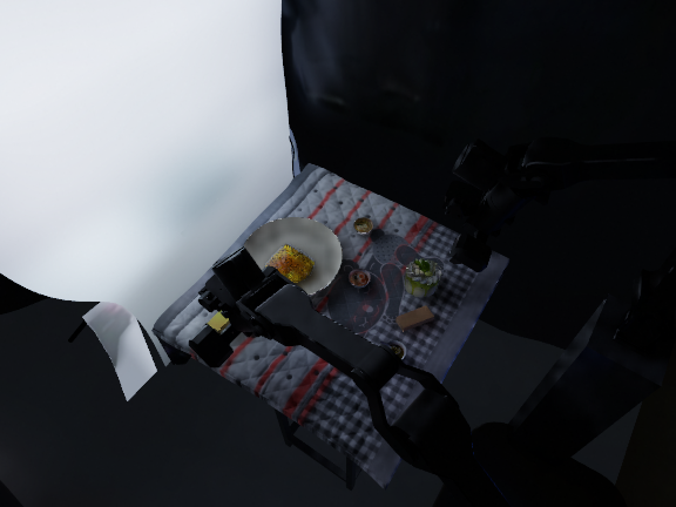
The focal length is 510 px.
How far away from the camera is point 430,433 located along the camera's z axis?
54.5cm

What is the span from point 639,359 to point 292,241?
704 millimetres

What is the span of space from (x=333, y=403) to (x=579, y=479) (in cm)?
85.4

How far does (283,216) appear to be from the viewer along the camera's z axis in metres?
1.111

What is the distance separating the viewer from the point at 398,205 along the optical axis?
112.7 centimetres

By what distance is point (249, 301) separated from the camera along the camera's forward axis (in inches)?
28.36

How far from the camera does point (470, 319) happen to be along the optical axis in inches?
37.53

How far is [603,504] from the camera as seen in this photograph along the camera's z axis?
126.5 centimetres

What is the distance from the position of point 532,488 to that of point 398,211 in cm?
82.0

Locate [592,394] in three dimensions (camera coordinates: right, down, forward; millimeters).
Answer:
(520, 290, 1008)

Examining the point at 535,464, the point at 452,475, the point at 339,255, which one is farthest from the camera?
the point at 535,464

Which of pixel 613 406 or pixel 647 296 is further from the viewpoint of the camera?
pixel 613 406

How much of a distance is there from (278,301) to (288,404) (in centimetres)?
25.2

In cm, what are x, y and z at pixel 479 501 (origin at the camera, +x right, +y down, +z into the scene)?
(15.9, 28.0, 56.5)

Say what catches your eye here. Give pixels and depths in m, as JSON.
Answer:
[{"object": "plate", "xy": [310, 230], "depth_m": 1.078}]

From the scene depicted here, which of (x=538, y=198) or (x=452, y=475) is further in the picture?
(x=538, y=198)

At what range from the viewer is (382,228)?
108.9cm

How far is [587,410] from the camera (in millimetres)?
1054
